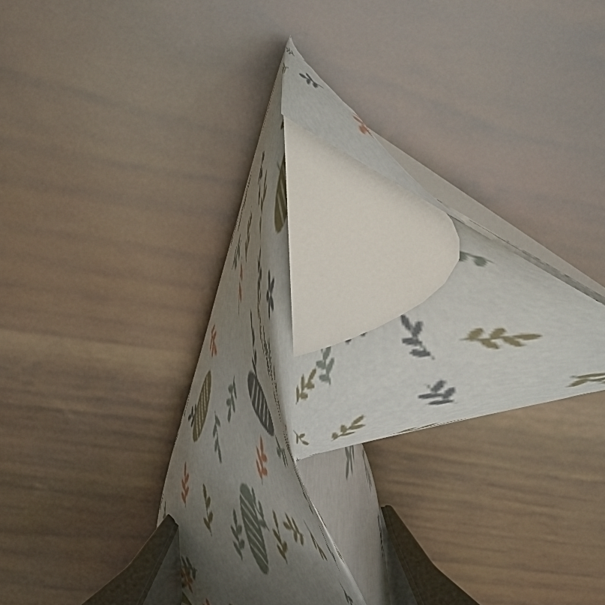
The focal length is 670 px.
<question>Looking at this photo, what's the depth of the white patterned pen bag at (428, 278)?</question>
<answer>85 millimeters</answer>
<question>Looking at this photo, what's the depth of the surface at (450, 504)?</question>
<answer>171 millimeters</answer>
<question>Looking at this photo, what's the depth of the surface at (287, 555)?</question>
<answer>122 millimeters</answer>
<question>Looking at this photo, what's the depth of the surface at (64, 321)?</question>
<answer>148 millimeters</answer>
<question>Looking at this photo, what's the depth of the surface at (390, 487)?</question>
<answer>169 millimeters</answer>
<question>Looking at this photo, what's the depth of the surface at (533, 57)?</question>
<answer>125 millimeters</answer>
